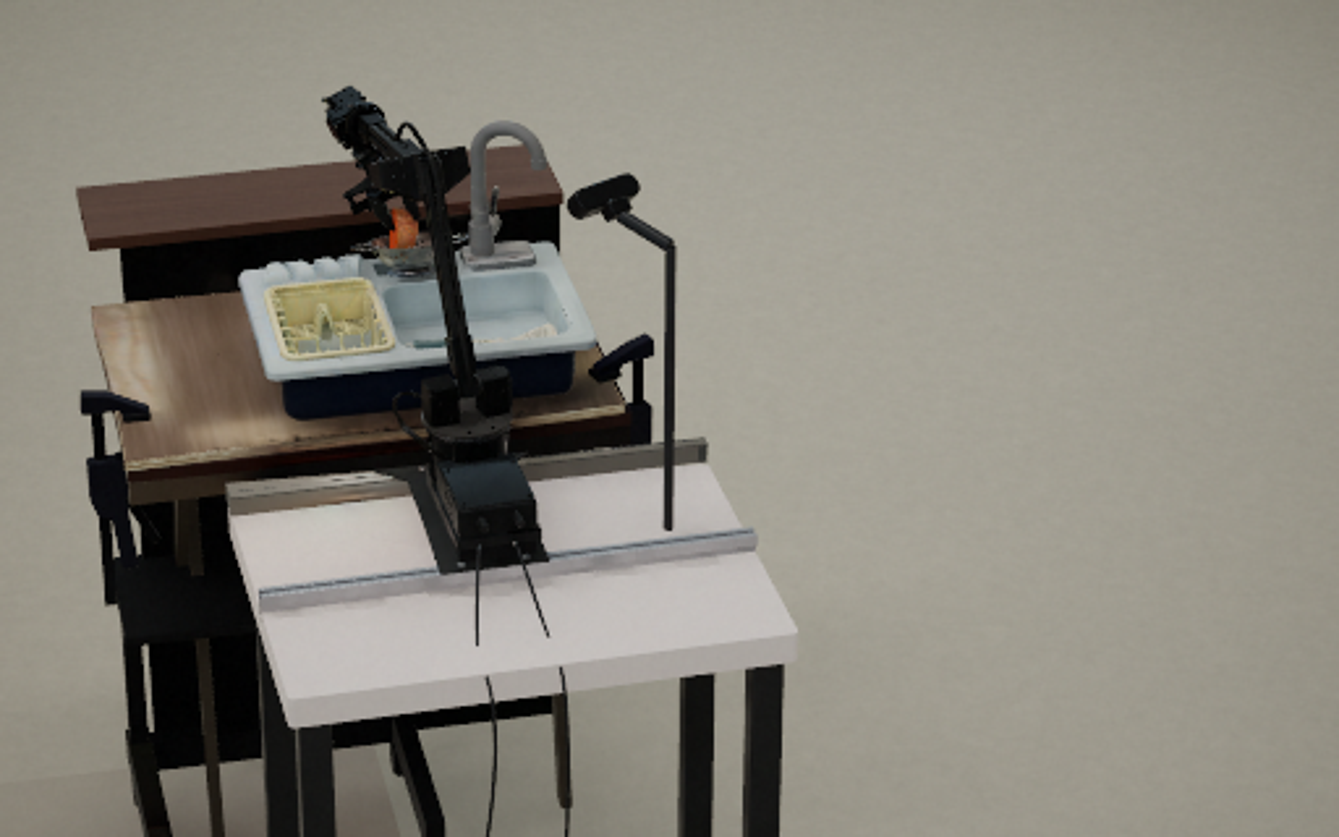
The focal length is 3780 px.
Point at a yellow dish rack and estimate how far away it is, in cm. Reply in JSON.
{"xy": [309, 312], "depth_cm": 450.0}
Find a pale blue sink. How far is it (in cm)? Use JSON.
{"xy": [521, 289], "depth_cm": 457.1}
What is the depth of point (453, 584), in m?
4.16
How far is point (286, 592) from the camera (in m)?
4.11
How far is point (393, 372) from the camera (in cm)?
437.8
